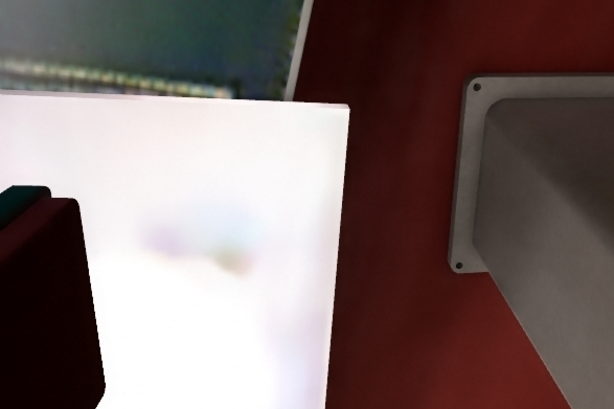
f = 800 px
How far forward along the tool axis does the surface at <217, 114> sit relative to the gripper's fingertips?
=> 0.129 m.
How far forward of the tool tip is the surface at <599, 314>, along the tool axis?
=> 0.337 m.
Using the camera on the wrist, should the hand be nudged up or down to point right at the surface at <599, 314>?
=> Down.
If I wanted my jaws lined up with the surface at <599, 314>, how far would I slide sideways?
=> 0.119 m to the right.
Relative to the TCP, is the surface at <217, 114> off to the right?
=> No.
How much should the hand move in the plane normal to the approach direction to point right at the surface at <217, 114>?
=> 0.043 m to the left; 0.012 m down.
